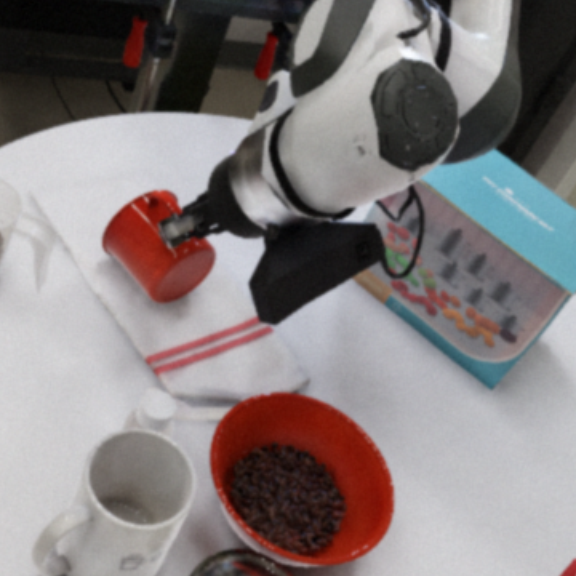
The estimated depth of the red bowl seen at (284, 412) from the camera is 0.785 m.
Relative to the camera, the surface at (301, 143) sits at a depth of 0.582 m.
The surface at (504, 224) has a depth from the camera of 0.907 m.
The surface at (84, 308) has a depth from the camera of 0.842 m.
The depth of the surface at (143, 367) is 0.818 m.
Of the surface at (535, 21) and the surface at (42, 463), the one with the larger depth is the surface at (535, 21).
